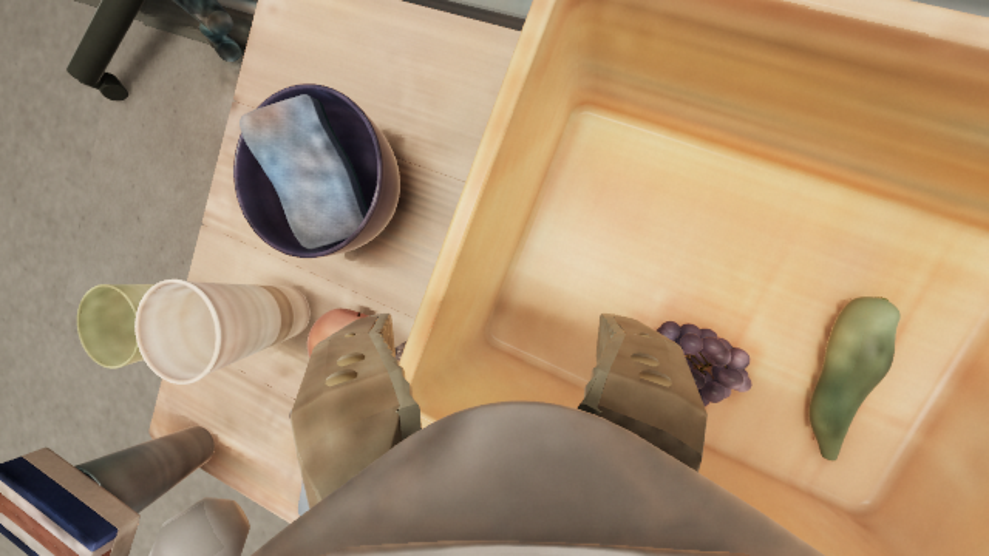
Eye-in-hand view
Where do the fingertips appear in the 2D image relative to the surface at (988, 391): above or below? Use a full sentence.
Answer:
The fingertips appear above the surface at (988, 391) in the 2D image.
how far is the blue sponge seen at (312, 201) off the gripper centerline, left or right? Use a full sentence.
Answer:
To be in line with the blue sponge seen at (312, 201), the fingertips should slide 159 mm left.
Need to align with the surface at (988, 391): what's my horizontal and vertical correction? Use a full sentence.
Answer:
In the plane normal to the approach direction, the tool must move to align with the surface at (988, 391) by 352 mm right and 80 mm down.
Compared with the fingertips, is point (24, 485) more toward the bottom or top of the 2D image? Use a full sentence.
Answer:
Point (24, 485) is nearer the bottom of the 2D image than the fingertips.
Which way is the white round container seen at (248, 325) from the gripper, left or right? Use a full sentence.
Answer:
In this image, the white round container seen at (248, 325) sits on the gripper's left.
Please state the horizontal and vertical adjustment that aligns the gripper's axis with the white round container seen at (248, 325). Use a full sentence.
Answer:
The sideways and vertical offset from the gripper's axis to the white round container seen at (248, 325) is 217 mm left and 59 mm down.
